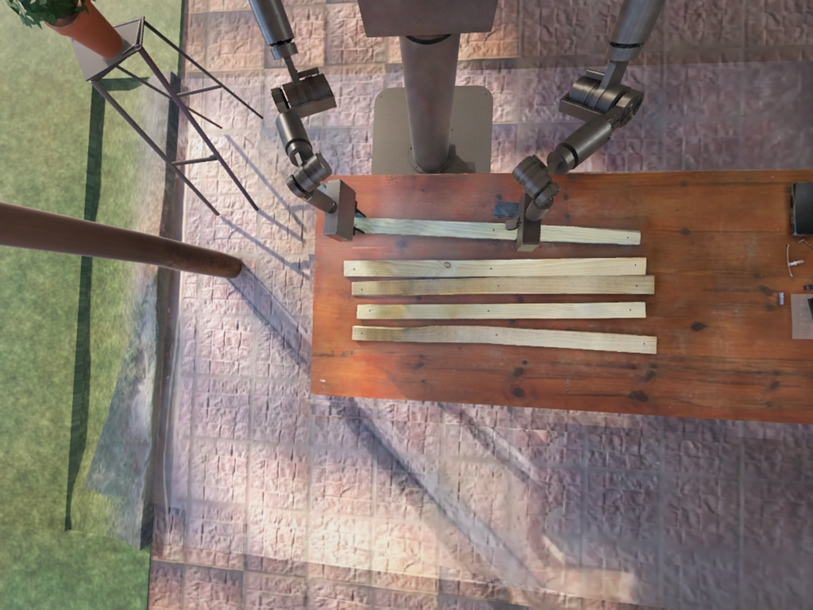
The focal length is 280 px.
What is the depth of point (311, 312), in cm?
173.1
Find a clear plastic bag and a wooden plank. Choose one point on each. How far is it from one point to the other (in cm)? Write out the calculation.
Clear plastic bag: pixel (800, 322), depth ≈ 81.4 cm
Wooden plank: pixel (472, 231), depth ≈ 88.9 cm
Gap in the image plane ≈ 97.8 cm
Depth gap = 88.9 - 81.4 = 7.5 cm
Total distance = √(gap in the image plane² + depth gap²) = √(97.8² + 7.5²) = 98.1 cm
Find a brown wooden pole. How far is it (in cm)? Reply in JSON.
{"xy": [136, 245], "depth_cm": 114.3}
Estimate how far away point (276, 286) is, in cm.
175.5
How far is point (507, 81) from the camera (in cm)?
165.5
